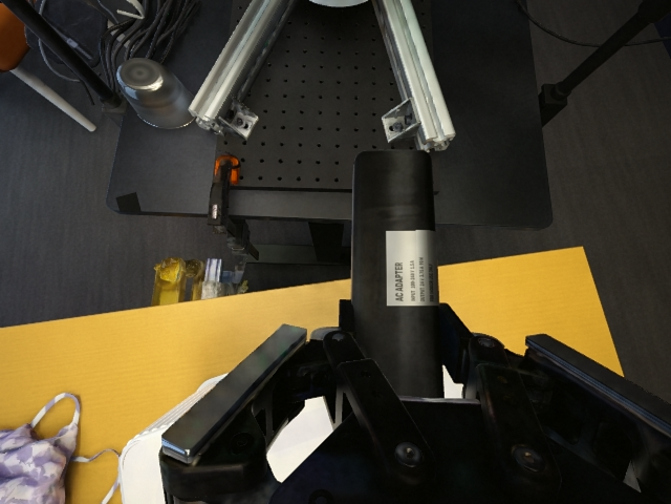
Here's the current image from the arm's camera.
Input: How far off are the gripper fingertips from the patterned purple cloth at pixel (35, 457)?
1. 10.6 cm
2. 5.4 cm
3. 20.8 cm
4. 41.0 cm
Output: 4. 41.0 cm
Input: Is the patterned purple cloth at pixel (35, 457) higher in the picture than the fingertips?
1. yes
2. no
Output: 2. no
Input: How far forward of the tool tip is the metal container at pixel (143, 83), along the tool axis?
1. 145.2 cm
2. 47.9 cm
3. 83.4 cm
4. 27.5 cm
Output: 4. 27.5 cm
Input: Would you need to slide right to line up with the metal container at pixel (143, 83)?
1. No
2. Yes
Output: 1. No
